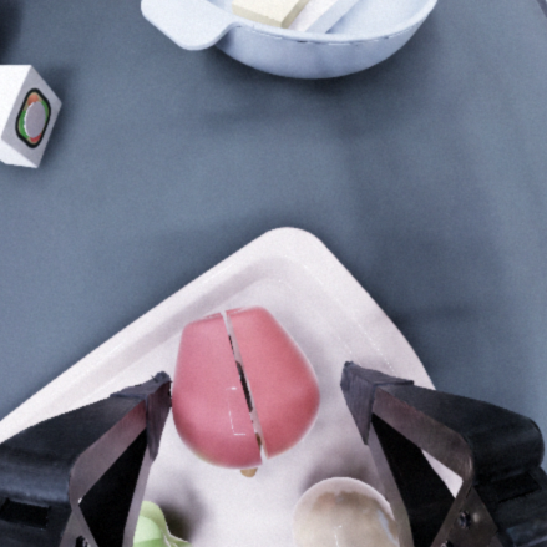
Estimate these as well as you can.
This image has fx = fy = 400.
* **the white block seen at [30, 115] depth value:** 151 mm
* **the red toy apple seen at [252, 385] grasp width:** 47 mm
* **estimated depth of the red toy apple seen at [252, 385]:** 112 mm
